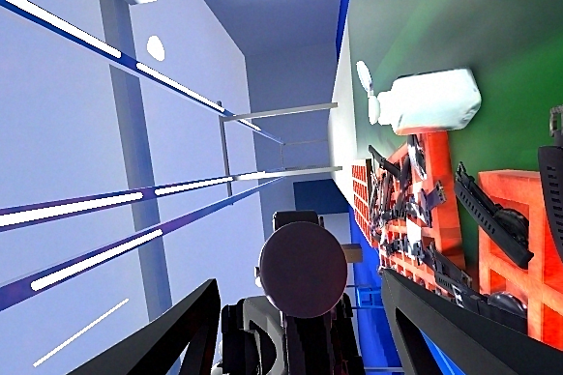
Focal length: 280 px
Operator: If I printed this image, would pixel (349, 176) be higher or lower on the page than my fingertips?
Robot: higher
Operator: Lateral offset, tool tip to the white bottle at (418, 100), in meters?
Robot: right by 0.152 meters
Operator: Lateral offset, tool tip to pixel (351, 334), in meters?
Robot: right by 0.047 meters
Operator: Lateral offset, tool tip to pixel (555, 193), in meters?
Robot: right by 0.165 meters
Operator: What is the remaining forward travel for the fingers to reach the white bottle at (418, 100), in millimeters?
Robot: 255 millimeters
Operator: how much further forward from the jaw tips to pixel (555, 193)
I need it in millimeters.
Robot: 72 millimeters
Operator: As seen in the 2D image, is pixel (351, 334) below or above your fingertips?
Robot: below
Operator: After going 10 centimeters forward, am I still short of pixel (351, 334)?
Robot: no
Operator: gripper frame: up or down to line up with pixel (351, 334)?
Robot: down
